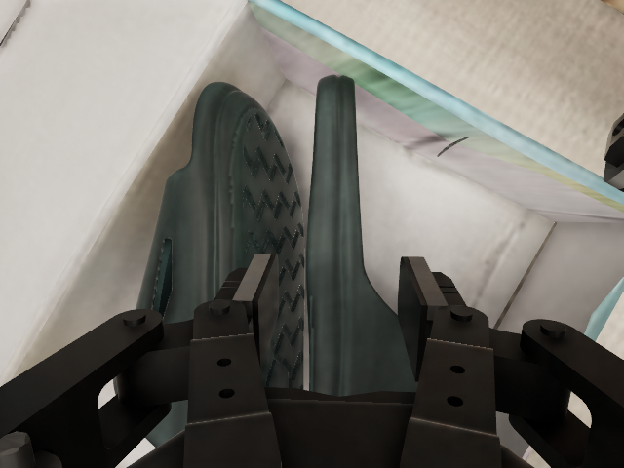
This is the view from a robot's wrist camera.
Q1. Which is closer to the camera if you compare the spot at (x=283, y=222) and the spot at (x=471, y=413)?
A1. spot at (x=471, y=413)

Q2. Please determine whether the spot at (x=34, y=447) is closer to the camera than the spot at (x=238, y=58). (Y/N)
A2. Y

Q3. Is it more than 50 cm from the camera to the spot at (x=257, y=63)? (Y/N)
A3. N

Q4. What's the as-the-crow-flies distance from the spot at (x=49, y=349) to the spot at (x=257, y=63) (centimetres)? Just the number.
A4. 16.9

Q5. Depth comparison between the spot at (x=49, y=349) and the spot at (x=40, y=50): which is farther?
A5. spot at (x=40, y=50)

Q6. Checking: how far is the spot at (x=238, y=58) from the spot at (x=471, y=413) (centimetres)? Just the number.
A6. 19.8

